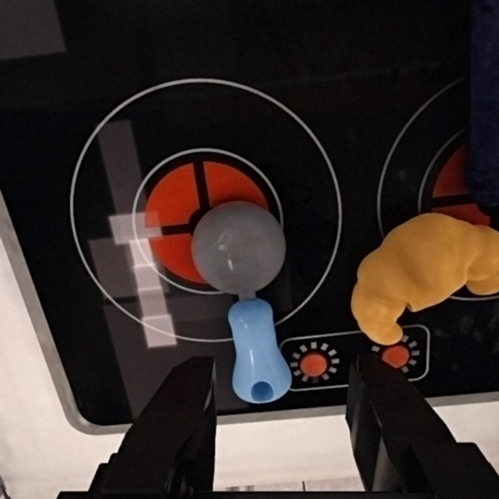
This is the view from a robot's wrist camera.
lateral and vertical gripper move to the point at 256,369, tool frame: 7 mm left and 19 mm down
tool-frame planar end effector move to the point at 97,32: 60 mm left and 103 mm up
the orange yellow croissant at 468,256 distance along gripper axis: 29 mm
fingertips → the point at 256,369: 37 mm
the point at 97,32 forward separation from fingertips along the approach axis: 50 mm
